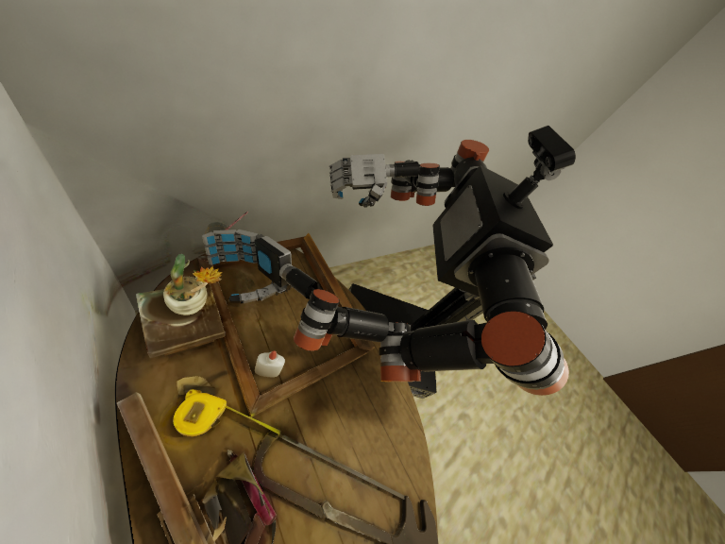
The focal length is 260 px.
From the camera's viewpoint, the farther of the long wooden strip near (179, 523) and the hacksaw near (409, 535) is the hacksaw.
The image puts the cream pot near (184, 293) at a depth of 2.1 ft.
From the lens, the spot at (547, 54) is about 4.1 ft away.
Seen from the camera, the white glue bottle near (269, 367) lies at a depth of 2.2 ft.
From the viewpoint of this photo, the spot at (404, 220) is 6.7 ft away.
From where the picture was taken, the spot at (457, 113) is about 4.2 ft away.
In this image, the depth of the spot at (119, 82) is roughly 2.1 ft.
